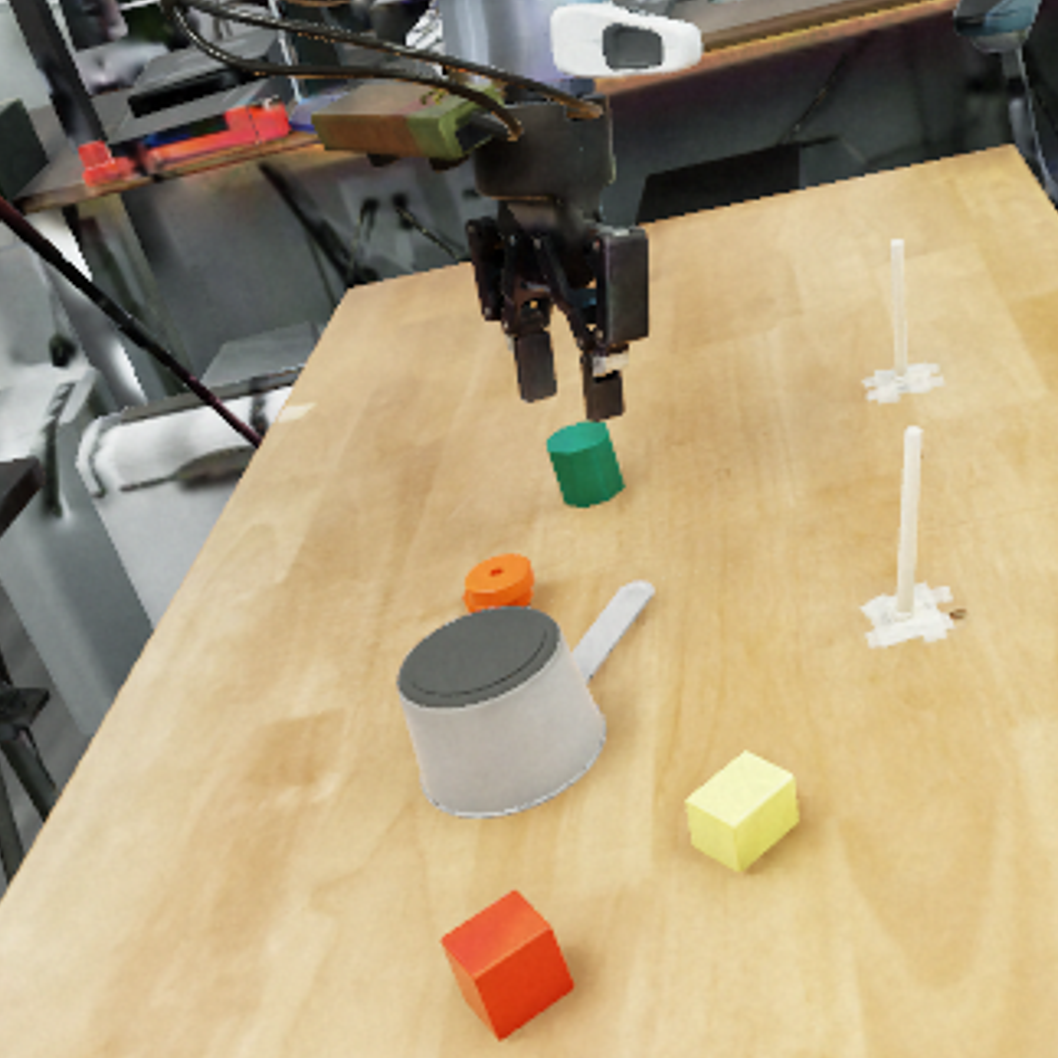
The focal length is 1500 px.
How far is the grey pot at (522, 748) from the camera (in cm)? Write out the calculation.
True span ≈ 8.5 cm
Edge pixels: (517, 606), (563, 790)
Span in the image = √((563 − 517)² + (790 − 606)²) = 190 px
Depth = focal length × true span ÷ span in the image = 1500 × 8.5 ÷ 190 = 67.1 cm
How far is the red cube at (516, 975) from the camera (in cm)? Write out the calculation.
True span ≈ 4.2 cm
Edge pixels: (475, 914), (540, 1011)
Span in the image = √((540 − 475)² + (1011 − 914)²) = 117 px
Depth = focal length × true span ÷ span in the image = 1500 × 4.2 ÷ 117 = 53.8 cm
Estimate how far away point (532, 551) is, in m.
0.85
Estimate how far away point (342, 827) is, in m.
0.67
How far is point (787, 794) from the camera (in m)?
0.59
